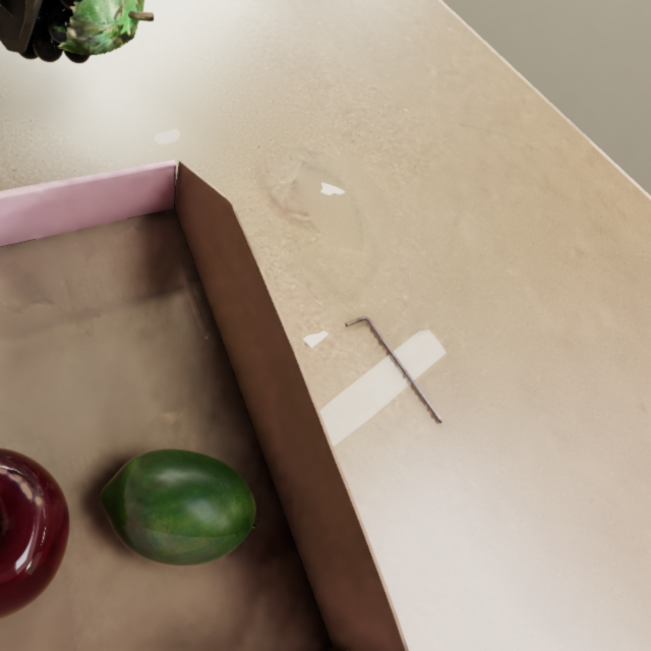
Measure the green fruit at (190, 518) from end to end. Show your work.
Actual size ~ 7.0 cm
Endpoints: (131, 458), (226, 554)
Size in pixels = sqrt((226 - 131)**2 + (554 - 458)**2) = 135 px
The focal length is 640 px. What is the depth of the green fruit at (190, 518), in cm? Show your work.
Distance from the camera = focal length * actual size / size in pixels = 640 * 7.0 / 135 = 33.2 cm
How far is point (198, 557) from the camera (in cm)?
32.7
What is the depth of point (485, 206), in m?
0.51
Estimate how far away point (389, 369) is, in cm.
43.6
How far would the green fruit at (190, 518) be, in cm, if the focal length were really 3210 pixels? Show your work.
Distance from the camera = focal length * actual size / size in pixels = 3210 * 7.0 / 135 = 166.4 cm
